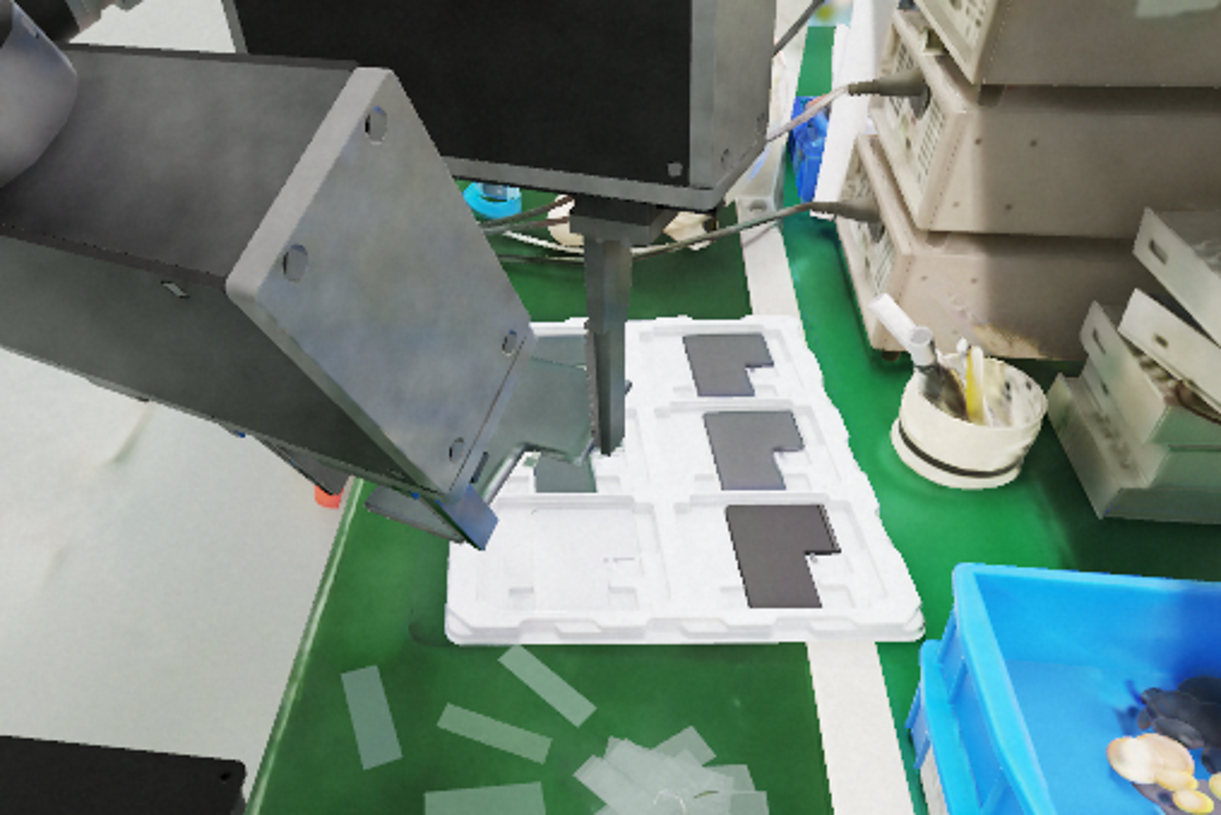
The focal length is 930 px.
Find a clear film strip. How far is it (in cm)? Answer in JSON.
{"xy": [474, 727], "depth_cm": 51.1}
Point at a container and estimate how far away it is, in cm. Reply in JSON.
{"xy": [1128, 361], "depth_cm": 59.7}
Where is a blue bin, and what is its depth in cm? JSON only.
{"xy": [948, 741], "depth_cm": 42.9}
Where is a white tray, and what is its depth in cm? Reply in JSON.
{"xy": [563, 585], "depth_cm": 58.3}
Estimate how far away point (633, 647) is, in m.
0.550
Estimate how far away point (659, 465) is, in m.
0.647
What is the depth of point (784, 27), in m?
0.846
